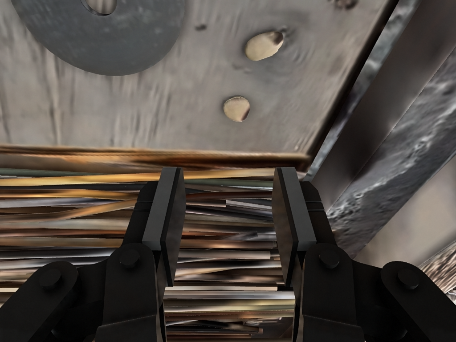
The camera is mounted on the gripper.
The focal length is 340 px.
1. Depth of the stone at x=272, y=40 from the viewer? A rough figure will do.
Approximately 0.21 metres
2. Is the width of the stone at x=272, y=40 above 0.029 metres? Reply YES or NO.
NO
